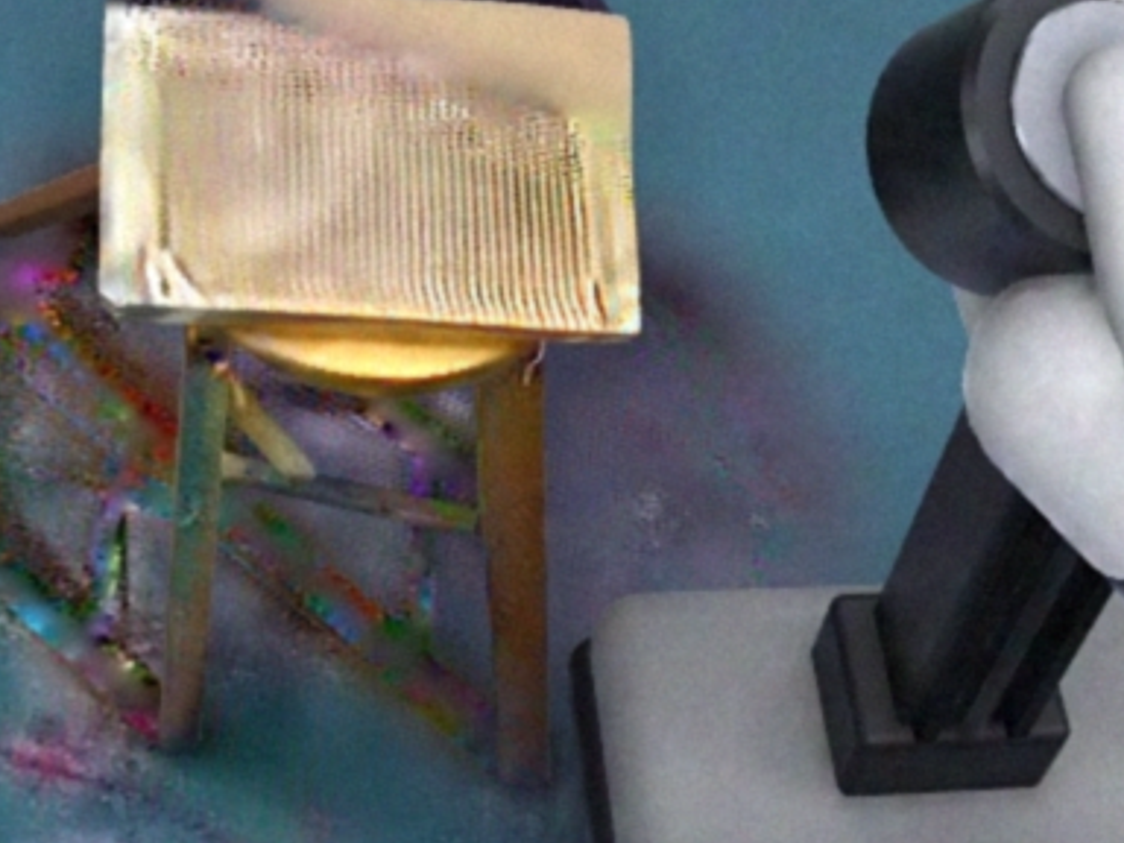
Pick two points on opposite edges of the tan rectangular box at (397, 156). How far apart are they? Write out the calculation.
Physical size ≈ 33.6 cm
Endpoints: (102, 143), (632, 168)
Apparent size = √((632 - 102)² + (168 - 143)²) = 531 px
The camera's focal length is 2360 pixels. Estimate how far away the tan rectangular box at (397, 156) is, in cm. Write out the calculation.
Depth = focal length × physical size / apparent size = 2360 × 33.6 / 531 = 149.3 cm
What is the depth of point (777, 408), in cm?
218.1
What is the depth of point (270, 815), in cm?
187.6
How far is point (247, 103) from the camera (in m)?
1.517
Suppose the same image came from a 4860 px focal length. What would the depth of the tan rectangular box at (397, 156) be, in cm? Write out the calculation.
Depth = focal length × physical size / apparent size = 4860 × 33.6 / 531 = 307.5 cm
